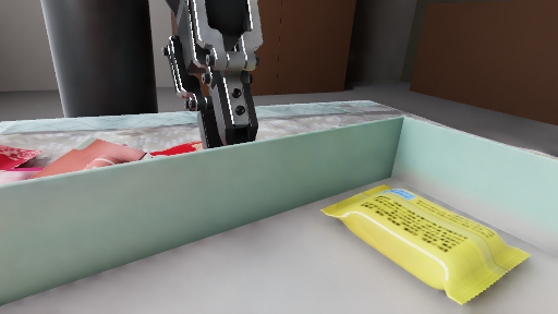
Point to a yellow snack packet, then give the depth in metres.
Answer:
(447, 245), 0.139 metres

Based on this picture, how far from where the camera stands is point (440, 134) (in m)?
0.208

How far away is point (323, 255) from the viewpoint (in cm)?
15.7

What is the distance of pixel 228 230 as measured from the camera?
0.172 meters

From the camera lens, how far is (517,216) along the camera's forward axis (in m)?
0.179

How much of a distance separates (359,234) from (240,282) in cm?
6.9

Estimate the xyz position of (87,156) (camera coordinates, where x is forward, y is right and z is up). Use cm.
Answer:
(19.3, -11.9, 0.0)

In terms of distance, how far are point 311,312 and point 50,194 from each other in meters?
0.111

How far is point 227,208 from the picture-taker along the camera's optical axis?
166 mm

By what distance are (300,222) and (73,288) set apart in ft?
0.370

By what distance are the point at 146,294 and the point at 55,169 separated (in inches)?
4.15

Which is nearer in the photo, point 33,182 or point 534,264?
point 33,182

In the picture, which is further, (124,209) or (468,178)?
(468,178)

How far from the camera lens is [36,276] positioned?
124 millimetres

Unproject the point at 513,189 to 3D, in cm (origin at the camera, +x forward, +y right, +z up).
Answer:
(17.8, 13.5, -1.8)

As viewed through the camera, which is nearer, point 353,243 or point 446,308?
point 446,308

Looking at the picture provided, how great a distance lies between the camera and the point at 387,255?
0.154 meters

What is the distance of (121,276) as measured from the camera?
13.7 centimetres
